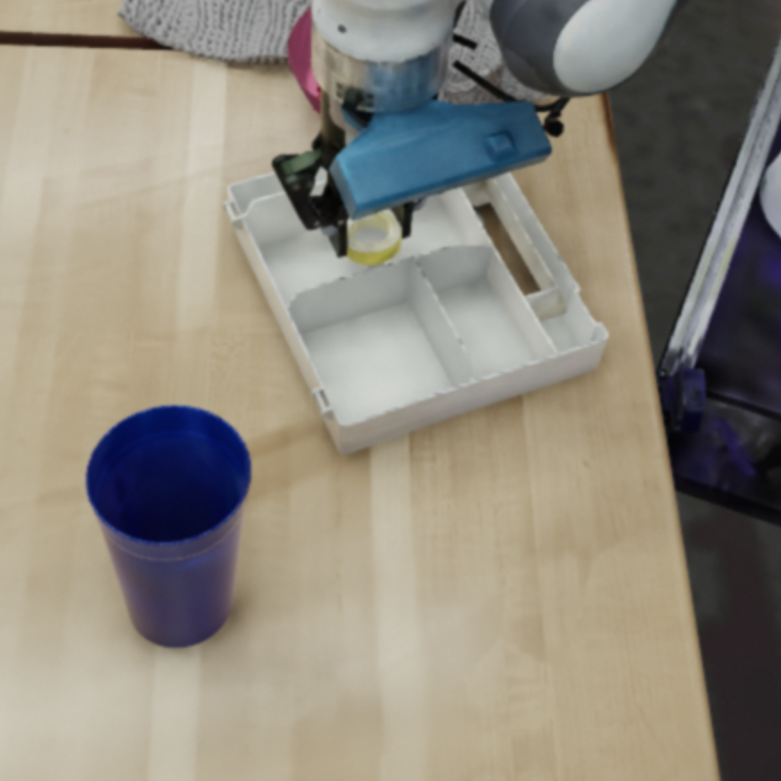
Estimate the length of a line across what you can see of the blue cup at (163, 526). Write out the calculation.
True size ≈ 7.8 cm
Edge pixels: (101, 526), (241, 526)
Size in pixels = 241 - 101 = 140 px
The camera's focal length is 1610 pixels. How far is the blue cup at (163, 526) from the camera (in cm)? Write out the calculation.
Depth = focal length * true size / size in pixels = 1610 * 7.8 / 140 = 89.7 cm
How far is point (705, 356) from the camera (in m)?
1.35
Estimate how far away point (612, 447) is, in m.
1.11
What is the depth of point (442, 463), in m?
1.09
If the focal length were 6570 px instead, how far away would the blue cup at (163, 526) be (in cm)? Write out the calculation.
Depth = focal length * true size / size in pixels = 6570 * 7.8 / 140 = 366.0 cm
